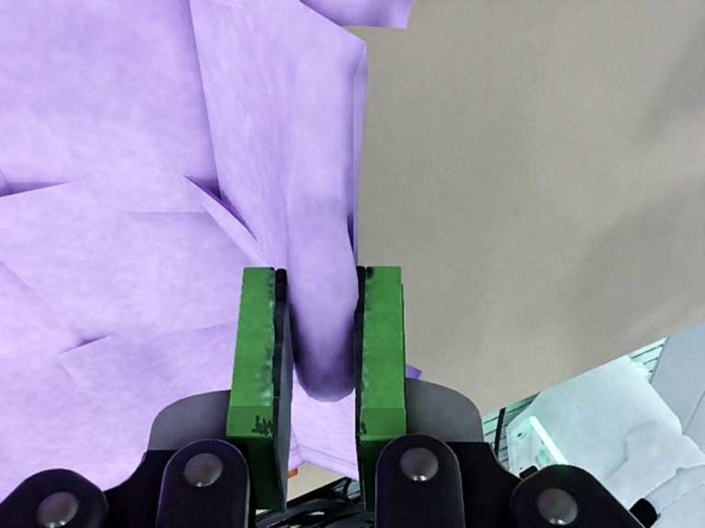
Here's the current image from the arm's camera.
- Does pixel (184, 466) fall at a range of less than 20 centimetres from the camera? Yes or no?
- Yes
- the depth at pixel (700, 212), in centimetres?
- Approximately 44.1 centimetres.
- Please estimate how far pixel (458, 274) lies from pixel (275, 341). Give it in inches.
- I'd say 10.3 inches.
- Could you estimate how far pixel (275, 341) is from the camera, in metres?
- Its depth is about 0.122 metres.
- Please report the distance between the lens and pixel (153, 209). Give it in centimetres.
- I'd say 21.9 centimetres.
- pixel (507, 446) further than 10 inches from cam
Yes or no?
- Yes
